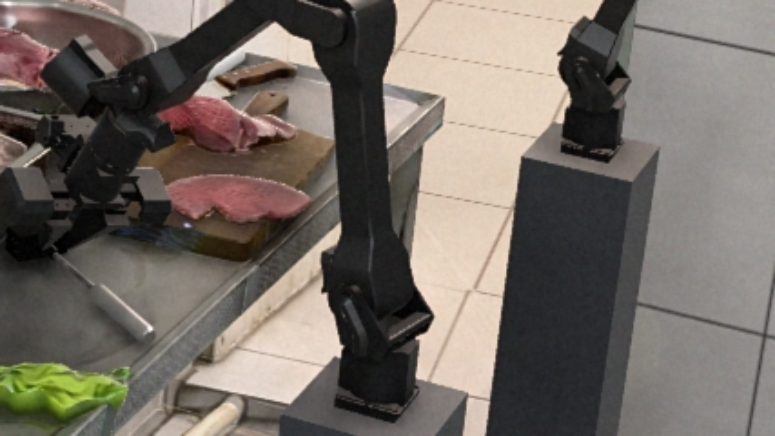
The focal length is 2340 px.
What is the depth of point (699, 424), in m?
3.653
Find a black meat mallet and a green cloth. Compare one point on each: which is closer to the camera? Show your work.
Black meat mallet: pixel (26, 235), depth ≈ 247.0 cm
Green cloth: pixel (53, 389), depth ≈ 216.2 cm
Comparison: 216.2 < 247.0
Closer: green cloth
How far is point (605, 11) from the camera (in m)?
2.840
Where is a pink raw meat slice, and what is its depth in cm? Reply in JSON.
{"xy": [202, 197], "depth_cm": 259.9}
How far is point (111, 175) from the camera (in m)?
2.361
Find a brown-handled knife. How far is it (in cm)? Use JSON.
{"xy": [222, 82], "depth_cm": 300.2}
